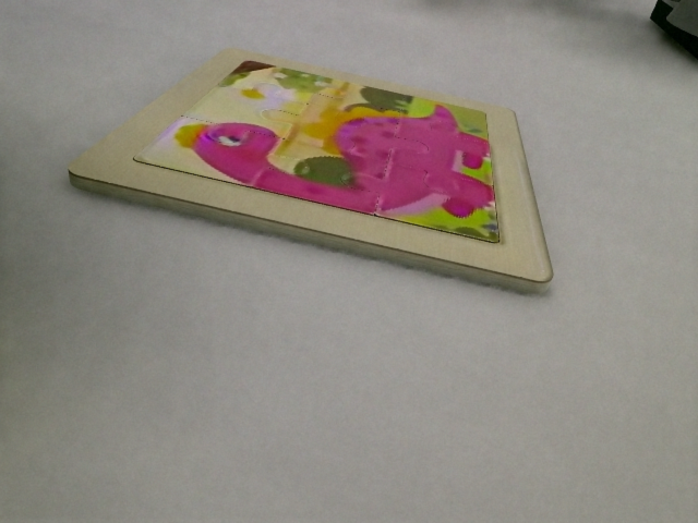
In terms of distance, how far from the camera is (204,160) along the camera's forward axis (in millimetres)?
138

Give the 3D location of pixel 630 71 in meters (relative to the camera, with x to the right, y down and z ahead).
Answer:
(0.154, -0.104, 0.310)

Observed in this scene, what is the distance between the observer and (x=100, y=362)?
0.292 ft

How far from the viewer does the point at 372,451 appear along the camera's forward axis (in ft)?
0.275

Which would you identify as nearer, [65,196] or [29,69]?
[65,196]

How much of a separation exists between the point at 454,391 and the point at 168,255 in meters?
0.061

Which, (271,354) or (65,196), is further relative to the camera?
(65,196)

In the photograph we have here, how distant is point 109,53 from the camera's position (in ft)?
0.653

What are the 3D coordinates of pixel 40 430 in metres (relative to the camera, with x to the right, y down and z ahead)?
(-0.042, 0.023, 0.078)

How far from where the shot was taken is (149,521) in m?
0.070

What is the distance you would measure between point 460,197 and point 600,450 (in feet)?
0.236

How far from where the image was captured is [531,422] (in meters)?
0.094

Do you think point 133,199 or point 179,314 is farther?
point 133,199

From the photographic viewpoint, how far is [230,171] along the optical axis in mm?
136

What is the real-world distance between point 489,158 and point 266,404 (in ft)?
0.363

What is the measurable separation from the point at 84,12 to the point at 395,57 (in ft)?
0.433

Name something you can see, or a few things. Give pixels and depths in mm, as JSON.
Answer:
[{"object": "wooden dinosaur puzzle board", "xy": [509, 260], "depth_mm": 125}]

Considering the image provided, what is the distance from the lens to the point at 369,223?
0.128m
